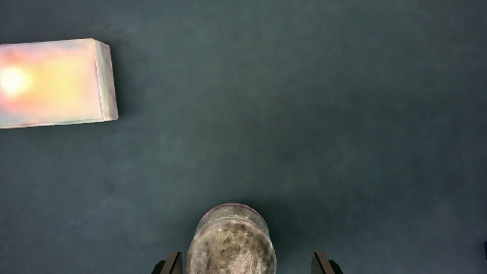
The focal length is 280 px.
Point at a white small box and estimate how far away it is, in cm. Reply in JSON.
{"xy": [60, 92], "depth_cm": 17.6}
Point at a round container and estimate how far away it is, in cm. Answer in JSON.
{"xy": [225, 212], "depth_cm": 19.6}
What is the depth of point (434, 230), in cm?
22.1
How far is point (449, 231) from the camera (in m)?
0.221
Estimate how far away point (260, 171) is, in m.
0.211
